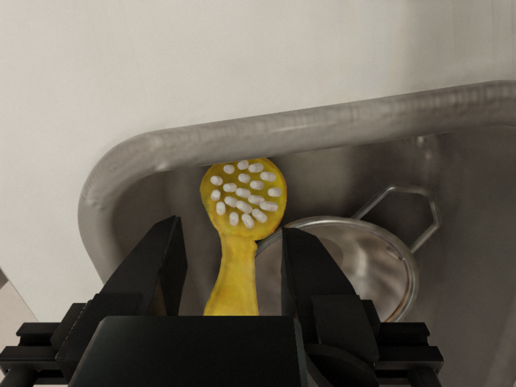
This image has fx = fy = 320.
Q1. How far are you from the yellow dish brush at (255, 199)? Measure from the fingertips. Give it in centimeters.
A1. 3.3 cm.

Q2. which way to nudge the arm for the spot at (100, 70), left or right
A2. Left.

Q3. For alignment with the spot at (356, 217), what lateral step should the arm take? Give it in centimeters.
A3. Right 5.4 cm.

Q4. What left-right and up-down translation of the end effector aligns it with the spot at (56, 307), leaving depth alone? Give it in centimeters.
A4. Left 8.3 cm / down 4.6 cm.

